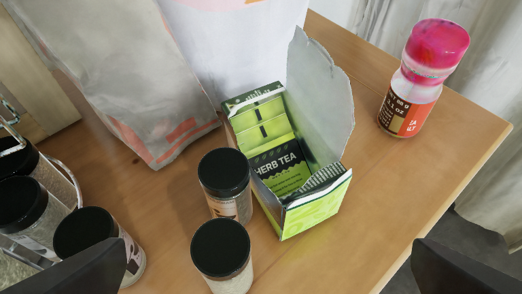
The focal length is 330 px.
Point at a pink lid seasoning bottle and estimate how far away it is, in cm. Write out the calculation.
Location: (410, 106)
Endpoints: (388, 88), (432, 108)
Span in the image = √((432 − 388)² + (108 − 88)²) = 48 px
Physical span ≈ 5.2 cm
Depth = focal length × physical span ÷ span in the image = 330 × 5.2 ÷ 48 = 35.8 cm
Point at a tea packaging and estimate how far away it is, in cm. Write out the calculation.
Location: (274, 124)
Endpoints: (259, 123), (267, 142)
Span in the image = √((267 − 259)² + (142 − 123)²) = 21 px
Physical span ≈ 2.2 cm
Depth = focal length × physical span ÷ span in the image = 330 × 2.2 ÷ 21 = 34.6 cm
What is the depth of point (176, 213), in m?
0.356
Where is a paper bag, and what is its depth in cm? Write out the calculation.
Location: (150, 62)
Endpoints: (78, 88), (168, 21)
Span in the image = √((168 − 78)² + (88 − 21)²) = 112 px
Physical span ≈ 9.4 cm
Depth = focal length × physical span ÷ span in the image = 330 × 9.4 ÷ 112 = 27.7 cm
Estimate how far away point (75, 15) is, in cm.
23.4
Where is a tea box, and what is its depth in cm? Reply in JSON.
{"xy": [323, 105], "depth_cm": 27.7}
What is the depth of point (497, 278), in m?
0.074
